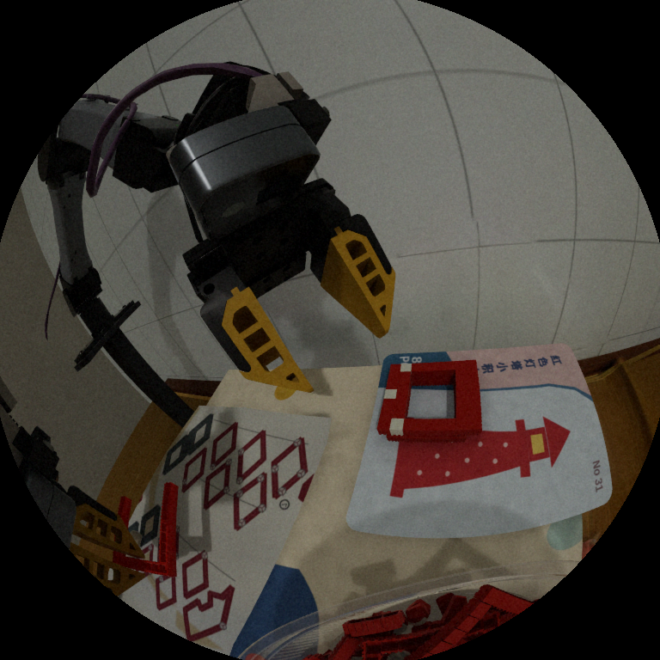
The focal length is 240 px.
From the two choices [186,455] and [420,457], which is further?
[186,455]

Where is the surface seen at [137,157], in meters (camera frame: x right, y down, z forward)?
(-0.150, -0.135, 0.104)

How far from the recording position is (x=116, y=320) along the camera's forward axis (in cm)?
35.0

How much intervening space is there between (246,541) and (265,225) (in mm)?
203

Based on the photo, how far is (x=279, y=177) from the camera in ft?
0.203

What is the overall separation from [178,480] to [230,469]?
0.229 feet

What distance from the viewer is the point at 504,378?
0.146m

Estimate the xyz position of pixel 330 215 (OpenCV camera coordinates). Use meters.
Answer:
(0.000, -0.061, 0.116)

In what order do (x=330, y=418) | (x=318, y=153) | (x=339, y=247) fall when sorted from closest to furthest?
(x=318, y=153) < (x=339, y=247) < (x=330, y=418)

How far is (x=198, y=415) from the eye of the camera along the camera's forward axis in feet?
0.760

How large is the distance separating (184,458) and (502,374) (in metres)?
0.306

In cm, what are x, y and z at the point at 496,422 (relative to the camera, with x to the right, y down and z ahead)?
(11.4, 6.3, 12.5)

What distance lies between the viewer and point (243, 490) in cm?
14.6

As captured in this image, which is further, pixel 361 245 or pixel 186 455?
pixel 186 455

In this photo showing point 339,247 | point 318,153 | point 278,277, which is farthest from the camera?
point 278,277

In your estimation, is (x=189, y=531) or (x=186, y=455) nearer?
(x=189, y=531)

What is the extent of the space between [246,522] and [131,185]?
0.946 ft

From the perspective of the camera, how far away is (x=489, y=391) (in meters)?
0.145

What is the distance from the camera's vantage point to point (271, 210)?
0.089 metres

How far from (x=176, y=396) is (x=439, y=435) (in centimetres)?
58.7

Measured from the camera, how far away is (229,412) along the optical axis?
221 millimetres

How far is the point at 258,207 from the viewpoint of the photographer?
0.078 m
